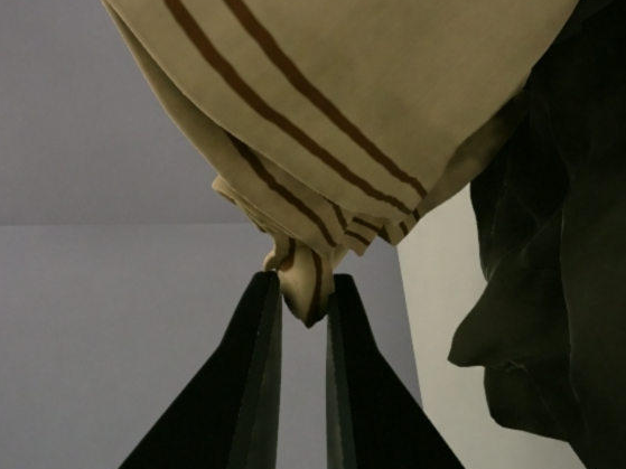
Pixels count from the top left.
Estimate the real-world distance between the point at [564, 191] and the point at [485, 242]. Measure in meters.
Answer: 0.043 m
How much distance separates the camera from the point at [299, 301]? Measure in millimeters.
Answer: 101 mm
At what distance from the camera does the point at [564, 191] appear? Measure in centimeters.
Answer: 10.6 cm
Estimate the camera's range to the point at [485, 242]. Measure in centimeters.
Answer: 14.7 cm
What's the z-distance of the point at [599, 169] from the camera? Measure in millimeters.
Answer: 80 mm
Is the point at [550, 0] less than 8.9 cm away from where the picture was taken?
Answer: yes
